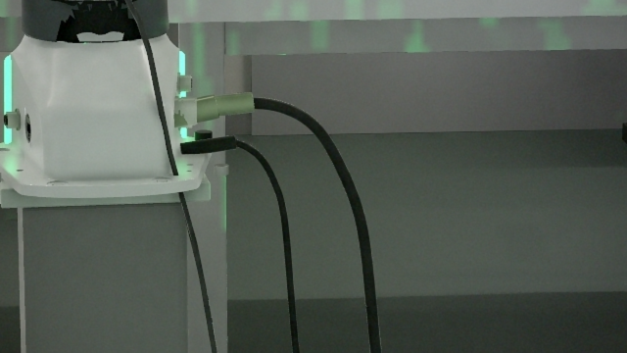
Input: Which object has the greater depth, the spot at pixel 103,334 or the spot at pixel 579,255?
Output: spot at pixel 579,255
Input: Which object has the greater depth, the spot at pixel 28,93 or the spot at pixel 393,302?
Output: spot at pixel 393,302
Input: Which object has the greater depth, the spot at pixel 55,12 or the spot at pixel 598,340?
Output: spot at pixel 598,340
Input: how far away is the spot at pixel 534,259 from the camera in this shot
Use meters. Number only.
Output: 4.1
